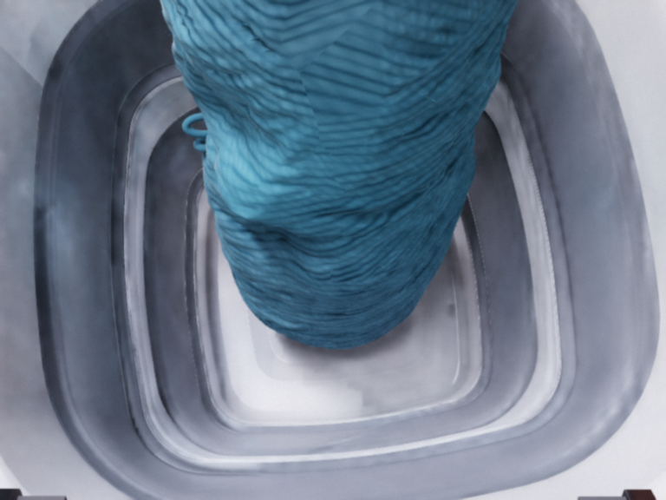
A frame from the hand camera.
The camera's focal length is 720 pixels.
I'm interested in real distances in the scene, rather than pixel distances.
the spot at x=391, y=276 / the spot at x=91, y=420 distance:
4.7 in
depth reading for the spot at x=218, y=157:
9.8 in
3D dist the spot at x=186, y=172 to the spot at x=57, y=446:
7.2 in
